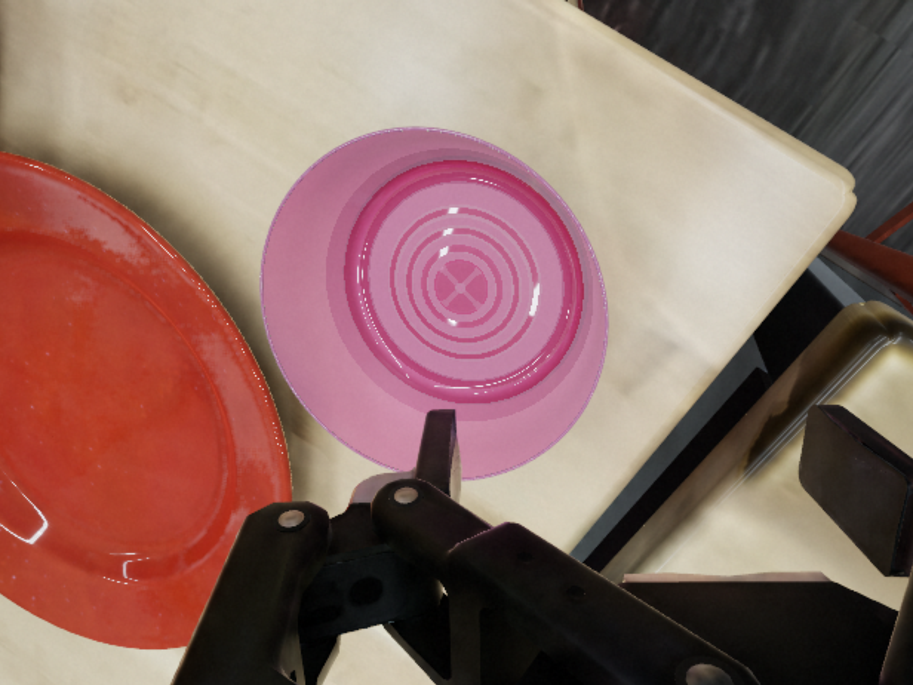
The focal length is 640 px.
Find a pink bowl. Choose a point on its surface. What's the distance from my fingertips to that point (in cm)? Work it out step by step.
Where the fingertips would meet: at (618, 420), depth ≈ 16.7 cm
Pink bowl: at (446, 245), depth ≈ 24.1 cm
Ahead = object depth - fingertip depth = 24.1 - 16.7 = 7.4 cm
Right of the fingertips ≈ -4.8 cm
Down from the fingertips ≈ -5.9 cm
Total distance = √(ahead² + right² + down²) = √(7.4² + (-4.8)² + (-5.9)²) = 10.6 cm
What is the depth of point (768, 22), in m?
0.981
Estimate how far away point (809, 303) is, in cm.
33.8
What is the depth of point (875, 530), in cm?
12.6
